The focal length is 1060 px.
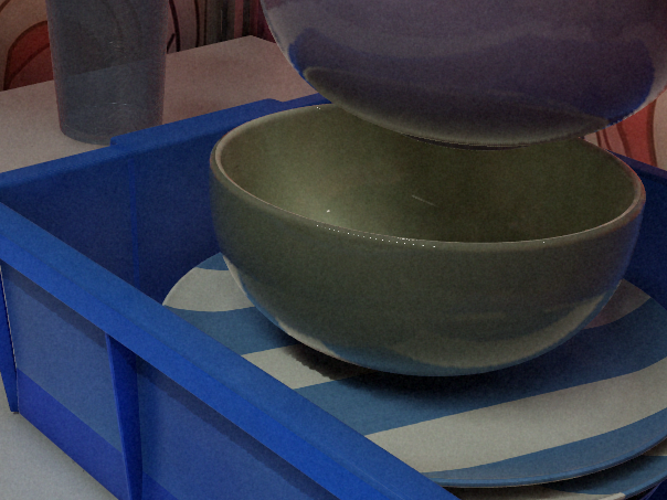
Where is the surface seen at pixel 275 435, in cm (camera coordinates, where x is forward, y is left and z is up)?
(27.3, 1.5, -4.8)

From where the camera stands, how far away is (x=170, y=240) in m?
0.451

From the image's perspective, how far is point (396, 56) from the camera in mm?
305

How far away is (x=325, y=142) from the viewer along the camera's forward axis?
44.4 cm

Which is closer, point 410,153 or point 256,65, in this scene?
point 410,153

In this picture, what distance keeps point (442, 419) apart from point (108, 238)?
15.9cm

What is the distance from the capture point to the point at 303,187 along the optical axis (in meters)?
0.441

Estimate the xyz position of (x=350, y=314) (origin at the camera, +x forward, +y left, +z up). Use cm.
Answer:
(32.8, -0.5, -2.0)

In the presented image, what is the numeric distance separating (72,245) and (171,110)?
347mm

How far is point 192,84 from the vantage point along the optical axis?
0.803 m

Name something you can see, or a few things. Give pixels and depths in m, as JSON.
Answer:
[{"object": "light green bowl", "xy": [313, 185], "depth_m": 0.444}]

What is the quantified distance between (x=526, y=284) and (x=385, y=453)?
0.086 meters

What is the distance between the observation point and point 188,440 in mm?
333

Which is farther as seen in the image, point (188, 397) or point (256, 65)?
point (256, 65)

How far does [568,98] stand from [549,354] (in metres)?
0.124

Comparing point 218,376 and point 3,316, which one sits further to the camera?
point 3,316

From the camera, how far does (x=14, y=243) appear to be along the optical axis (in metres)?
0.349

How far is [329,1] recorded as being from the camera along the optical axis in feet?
1.011
